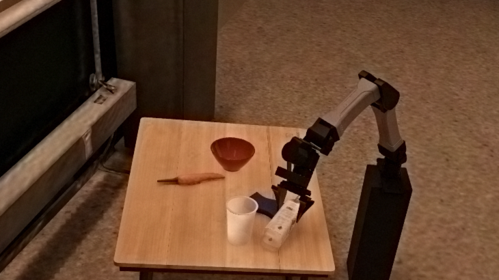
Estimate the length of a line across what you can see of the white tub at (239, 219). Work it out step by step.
True size ≈ 13.9 cm
Edge pixels: (241, 196), (241, 245)
Size in pixels = 245 - 196 = 49 px
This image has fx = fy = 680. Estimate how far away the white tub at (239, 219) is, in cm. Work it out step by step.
Depth = focal length * true size / size in pixels = 680 * 13.9 / 49 = 192.9 cm
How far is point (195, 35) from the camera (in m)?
2.793
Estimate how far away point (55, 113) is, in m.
2.494
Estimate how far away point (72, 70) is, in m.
2.547
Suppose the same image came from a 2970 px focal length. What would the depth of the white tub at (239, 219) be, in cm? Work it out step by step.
Depth = focal length * true size / size in pixels = 2970 * 13.9 / 49 = 842.5 cm
